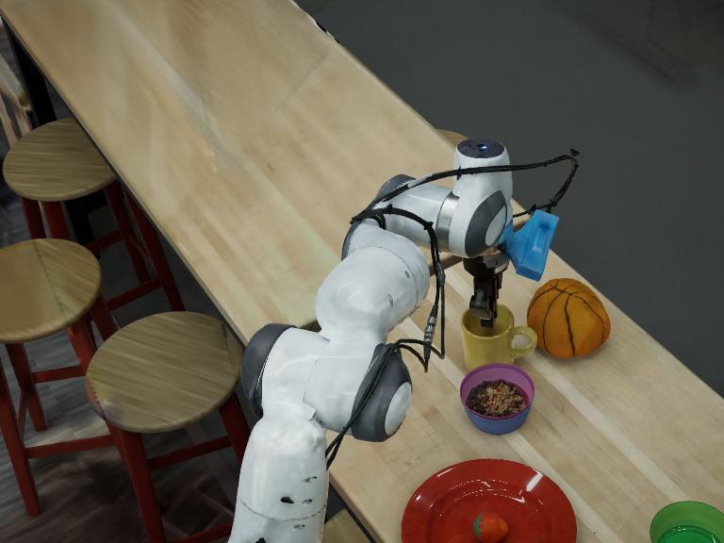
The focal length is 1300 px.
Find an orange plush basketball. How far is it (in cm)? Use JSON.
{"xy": [553, 312], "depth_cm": 215.0}
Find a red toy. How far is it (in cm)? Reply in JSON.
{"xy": [496, 527], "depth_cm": 191.1}
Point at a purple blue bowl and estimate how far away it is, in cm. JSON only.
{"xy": [499, 370], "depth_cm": 214.2}
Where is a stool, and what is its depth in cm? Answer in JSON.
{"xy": [50, 179], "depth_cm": 324.3}
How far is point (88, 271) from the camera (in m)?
2.974
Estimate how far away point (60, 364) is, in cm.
363.8
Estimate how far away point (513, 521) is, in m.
1.961
